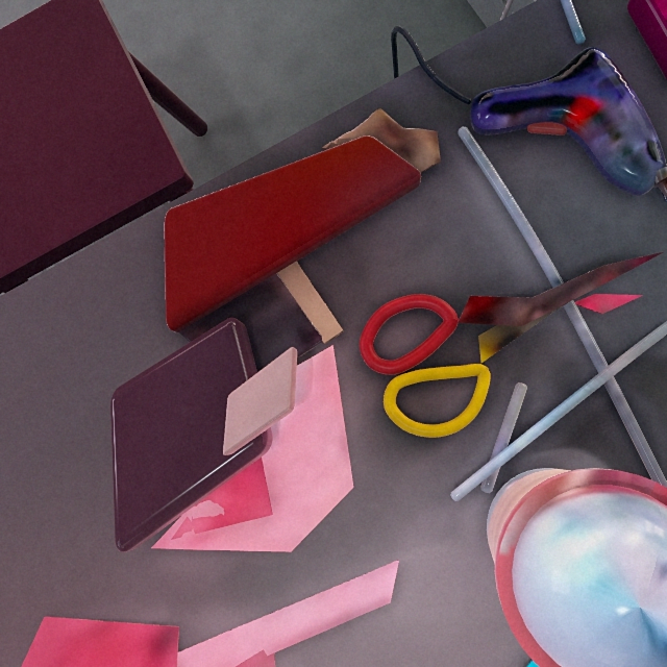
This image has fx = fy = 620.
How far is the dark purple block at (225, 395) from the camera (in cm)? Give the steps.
Physical size ≈ 15.6 cm
Opposite edges: (112, 478), (292, 347)
Size in pixels = √((292 - 112)² + (478 - 347)²) = 223 px
Depth = focal length × physical size / size in pixels = 620 × 15.6 / 223 = 43.4 cm
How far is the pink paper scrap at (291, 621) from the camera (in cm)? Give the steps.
Physical size ≈ 2.5 cm
Opposite edges: (285, 607), (300, 641)
Size in pixels = √((300 - 285)² + (641 - 607)²) = 37 px
Depth = focal length × physical size / size in pixels = 620 × 2.5 / 37 = 41.9 cm
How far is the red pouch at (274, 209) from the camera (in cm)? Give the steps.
Physical size ≈ 19.0 cm
Opposite edges: (164, 276), (383, 144)
Size in pixels = √((383 - 164)² + (276 - 144)²) = 256 px
Depth = focal length × physical size / size in pixels = 620 × 19.0 / 256 = 46.0 cm
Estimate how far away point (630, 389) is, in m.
0.429
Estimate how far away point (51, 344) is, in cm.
49.1
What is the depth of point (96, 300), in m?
0.492
